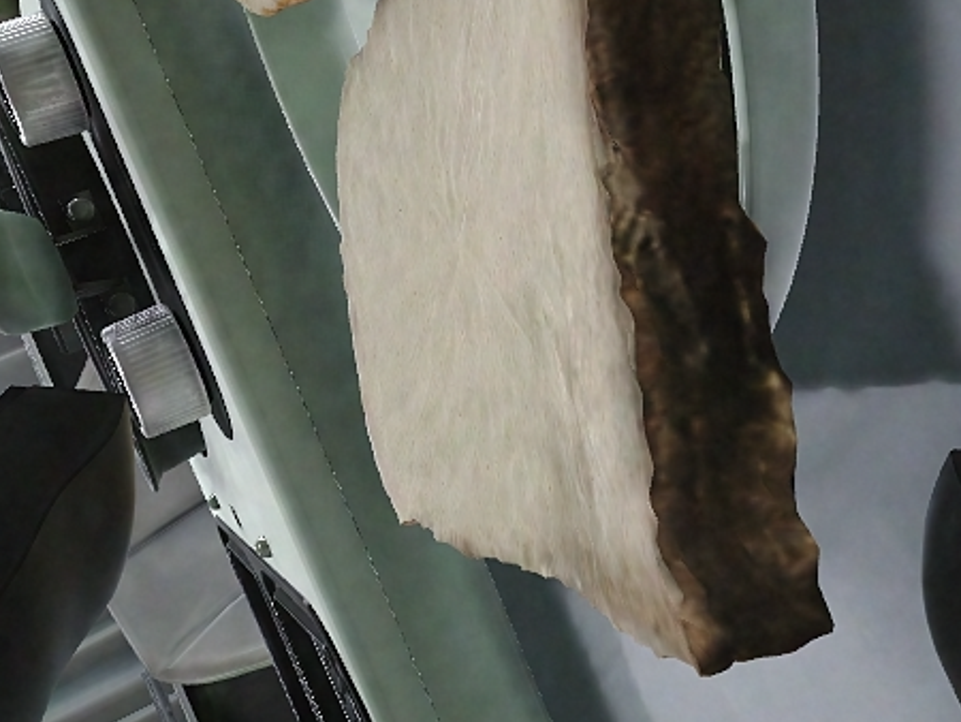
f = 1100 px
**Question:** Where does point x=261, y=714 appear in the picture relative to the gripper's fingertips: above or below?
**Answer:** Below

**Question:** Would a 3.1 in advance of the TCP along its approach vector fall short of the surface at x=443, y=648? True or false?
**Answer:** True

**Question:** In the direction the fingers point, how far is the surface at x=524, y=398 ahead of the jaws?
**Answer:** 3.0 cm

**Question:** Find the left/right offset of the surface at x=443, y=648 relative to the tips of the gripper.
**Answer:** 2.4 cm to the left

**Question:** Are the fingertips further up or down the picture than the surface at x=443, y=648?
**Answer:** Up

